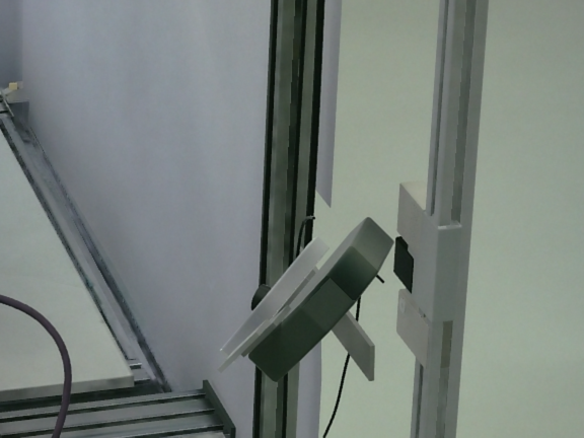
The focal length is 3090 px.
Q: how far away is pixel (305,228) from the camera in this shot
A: The estimated depth of pixel (305,228) from the camera is 8.1ft.
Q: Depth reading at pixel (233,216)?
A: The range from the camera to pixel (233,216) is 9.2ft.
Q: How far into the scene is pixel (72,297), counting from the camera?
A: Measured from the camera, pixel (72,297) is 10.1ft away.
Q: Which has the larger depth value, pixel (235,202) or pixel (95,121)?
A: Measured from the camera, the farther of pixel (235,202) and pixel (95,121) is pixel (95,121).
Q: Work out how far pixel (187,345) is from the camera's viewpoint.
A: The camera is separated from pixel (187,345) by 9.8ft.
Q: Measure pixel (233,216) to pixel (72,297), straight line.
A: Straight-line distance, pixel (233,216) to pixel (72,297): 1.1ft.
